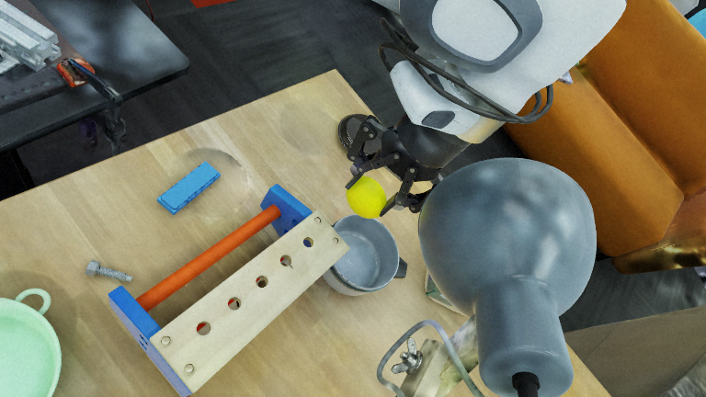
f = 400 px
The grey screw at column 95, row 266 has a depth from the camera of 496 millimeters.
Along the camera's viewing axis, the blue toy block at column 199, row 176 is 609 millimeters out.
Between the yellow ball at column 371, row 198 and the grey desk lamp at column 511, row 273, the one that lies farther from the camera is the yellow ball.
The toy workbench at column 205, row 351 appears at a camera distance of 415 millimeters.
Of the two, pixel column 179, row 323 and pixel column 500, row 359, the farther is pixel column 179, row 323.
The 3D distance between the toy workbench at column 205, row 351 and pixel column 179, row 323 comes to 40 millimeters.
